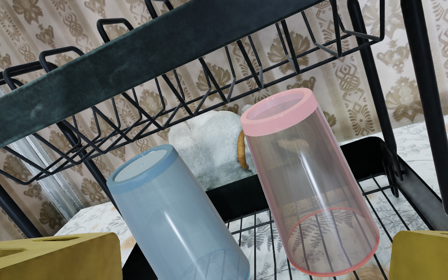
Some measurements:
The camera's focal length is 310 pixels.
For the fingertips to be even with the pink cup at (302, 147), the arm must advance 154 millimeters.
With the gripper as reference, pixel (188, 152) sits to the left.
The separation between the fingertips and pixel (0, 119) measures 119 millimeters.
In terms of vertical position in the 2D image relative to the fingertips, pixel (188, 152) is further up.
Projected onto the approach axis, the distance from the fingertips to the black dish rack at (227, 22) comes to 47 millimeters.
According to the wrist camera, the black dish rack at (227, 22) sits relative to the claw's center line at 57 millimeters up.
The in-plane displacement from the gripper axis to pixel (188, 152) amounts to 63 millimeters to the left and 72 millimeters down.
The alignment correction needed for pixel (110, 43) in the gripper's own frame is 49 millimeters to the left and 51 millimeters up.
